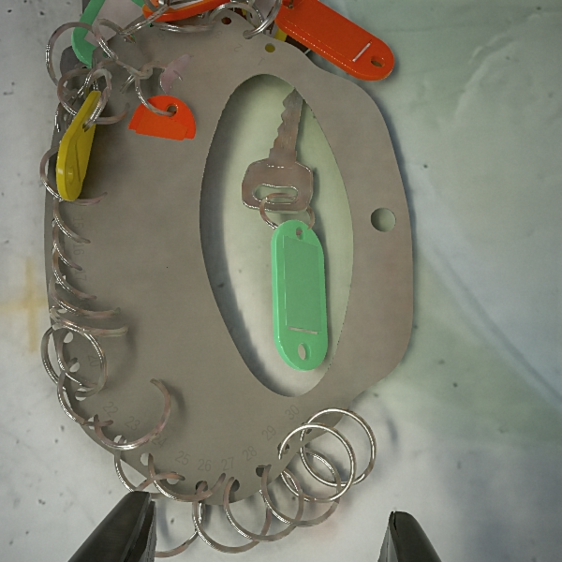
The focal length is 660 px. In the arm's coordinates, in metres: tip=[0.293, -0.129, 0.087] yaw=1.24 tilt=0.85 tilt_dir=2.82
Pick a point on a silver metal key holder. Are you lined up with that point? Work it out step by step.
Silver metal key holder: pixel (165, 378)
Going straight down, the gripper lands at: (274, 514)
Offset right in the image ~ -0.037 m
Offset up in the image ~ 0.037 m
Image right, in the arm's axes = (cos(yaw), sin(yaw)) = (cos(1.24), sin(1.24)) = (0.325, 0.946)
Image up, in the arm's axes = (-sin(yaw), cos(yaw)) = (-0.946, 0.325)
Move = offset right * image right + offset up * image up = -0.037 * (0.325, 0.946) + 0.037 * (-0.946, 0.325) = (-0.047, -0.023) m
Goal = tip + move = (0.293, -0.129) + (-0.047, -0.023) = (0.246, -0.152) m
Length of the move = sqrt((-0.047)**2 + (-0.023)**2) = 0.052 m
Lined up (within 0.02 m)? 0.052 >= 0.02, so no
